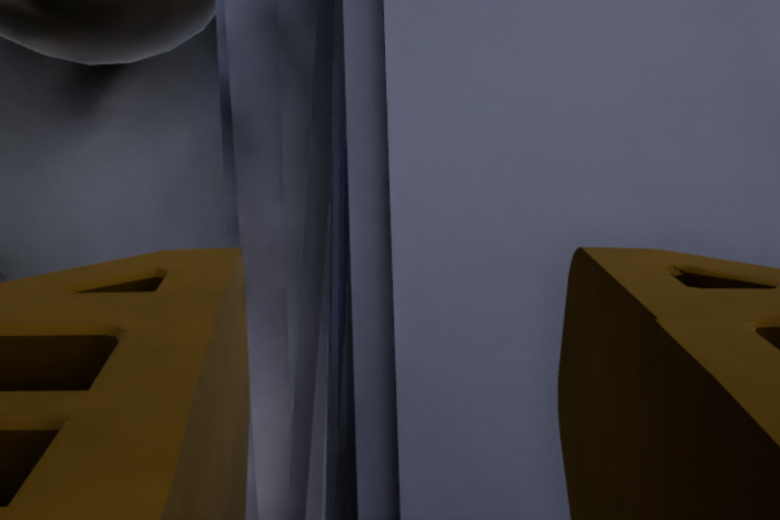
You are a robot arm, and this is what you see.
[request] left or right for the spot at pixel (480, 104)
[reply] Right, that's it.
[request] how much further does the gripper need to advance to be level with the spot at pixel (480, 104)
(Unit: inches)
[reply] About 2.0 in.
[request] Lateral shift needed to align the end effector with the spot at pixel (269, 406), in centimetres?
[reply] Just about 1.5 cm left.
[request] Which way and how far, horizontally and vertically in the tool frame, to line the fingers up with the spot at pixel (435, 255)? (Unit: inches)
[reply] Go 0.2 in right and 0.9 in down.
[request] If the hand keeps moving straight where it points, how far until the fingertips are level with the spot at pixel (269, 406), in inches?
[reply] Still 2.9 in.
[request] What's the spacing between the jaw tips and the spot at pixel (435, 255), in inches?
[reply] approx 1.9 in
